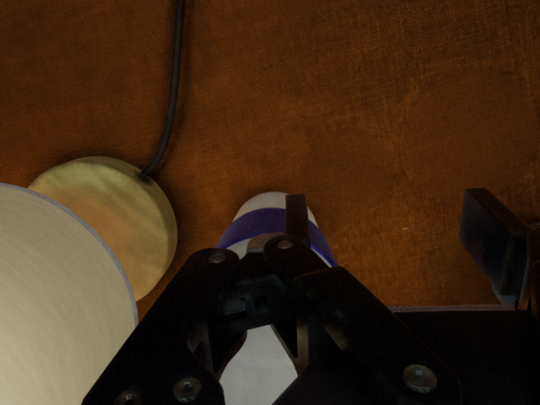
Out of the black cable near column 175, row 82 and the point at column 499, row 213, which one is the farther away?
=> black cable near column 175, row 82
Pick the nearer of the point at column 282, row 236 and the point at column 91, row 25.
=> point at column 282, row 236
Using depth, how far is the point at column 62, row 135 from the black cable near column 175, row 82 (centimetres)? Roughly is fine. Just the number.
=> 11
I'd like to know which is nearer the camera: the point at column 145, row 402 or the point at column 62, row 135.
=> point at column 145, row 402
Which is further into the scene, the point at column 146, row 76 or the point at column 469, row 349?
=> point at column 146, row 76
